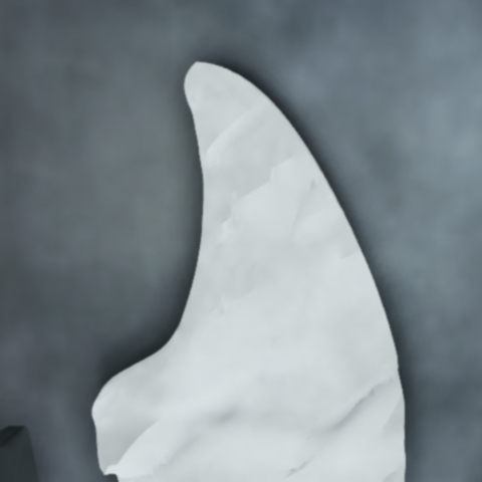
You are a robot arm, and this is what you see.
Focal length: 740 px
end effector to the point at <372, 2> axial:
0.025 meters
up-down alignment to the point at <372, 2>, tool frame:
up: 0.064 meters
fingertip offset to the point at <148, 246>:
left: 0.020 meters; up: 0.028 meters; forward: 0.017 meters
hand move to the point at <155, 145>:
left: 0.018 meters; up: 0.043 meters; forward: 0.020 meters
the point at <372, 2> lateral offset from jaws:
right: 0.016 meters
